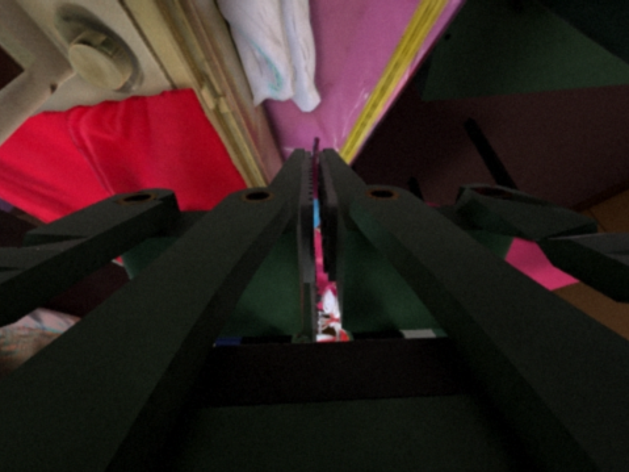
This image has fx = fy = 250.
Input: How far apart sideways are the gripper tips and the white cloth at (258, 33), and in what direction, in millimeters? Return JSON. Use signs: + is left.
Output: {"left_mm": 35}
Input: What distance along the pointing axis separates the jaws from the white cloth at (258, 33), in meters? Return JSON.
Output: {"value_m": 0.10}
